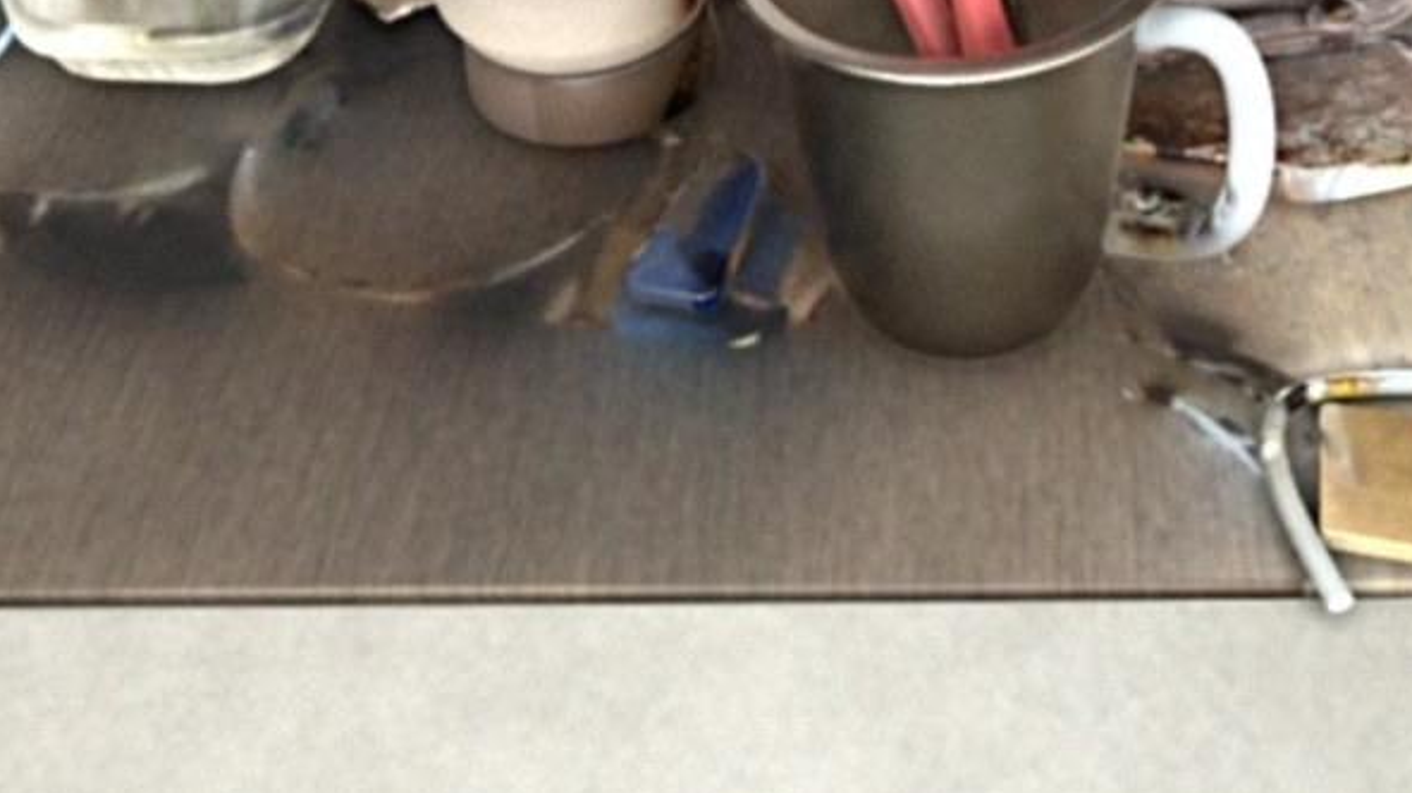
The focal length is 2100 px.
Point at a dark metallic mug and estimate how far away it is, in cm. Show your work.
Position in the image: (975, 256)
Endpoints: (800, 144), (1194, 4)
Size in pixels = sqrt((1194 - 800)^2 + (144 - 4)^2) = 418 px
Physical size ≈ 13.3 cm
Depth = focal length * physical size / size in pixels = 2100 * 13.3 / 418 = 66.8 cm
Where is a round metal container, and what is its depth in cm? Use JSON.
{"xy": [584, 75], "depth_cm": 82.8}
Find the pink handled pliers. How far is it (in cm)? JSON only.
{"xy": [983, 1], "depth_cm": 68.7}
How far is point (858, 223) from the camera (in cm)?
69.4
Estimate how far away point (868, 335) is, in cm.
75.0
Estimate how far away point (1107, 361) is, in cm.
72.8
